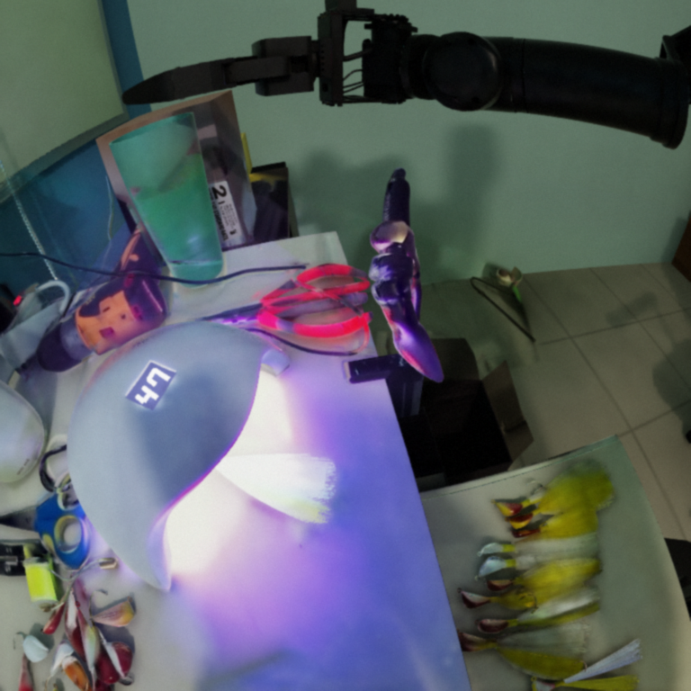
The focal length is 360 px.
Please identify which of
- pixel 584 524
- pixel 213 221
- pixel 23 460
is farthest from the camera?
pixel 213 221

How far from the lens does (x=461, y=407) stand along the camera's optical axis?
101.4 centimetres

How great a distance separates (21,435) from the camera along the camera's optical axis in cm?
21.3

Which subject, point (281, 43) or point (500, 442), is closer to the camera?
point (281, 43)

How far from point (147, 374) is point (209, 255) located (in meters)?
0.222

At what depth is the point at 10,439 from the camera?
20.0 centimetres

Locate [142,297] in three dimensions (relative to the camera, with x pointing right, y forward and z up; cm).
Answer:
(-19.0, 29.7, 4.5)

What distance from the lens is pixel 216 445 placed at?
173mm

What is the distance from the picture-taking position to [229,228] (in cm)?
48.4

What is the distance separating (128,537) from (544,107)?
42.8 centimetres

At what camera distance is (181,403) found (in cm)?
17.3

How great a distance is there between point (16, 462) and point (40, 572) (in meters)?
0.106

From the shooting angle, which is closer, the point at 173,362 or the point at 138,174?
the point at 173,362

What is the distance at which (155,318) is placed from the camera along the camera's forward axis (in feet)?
1.040

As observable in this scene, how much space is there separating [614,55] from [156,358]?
0.399 metres

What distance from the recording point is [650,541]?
0.224 m

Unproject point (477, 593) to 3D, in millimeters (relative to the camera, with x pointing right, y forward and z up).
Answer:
(109, 234, -205)
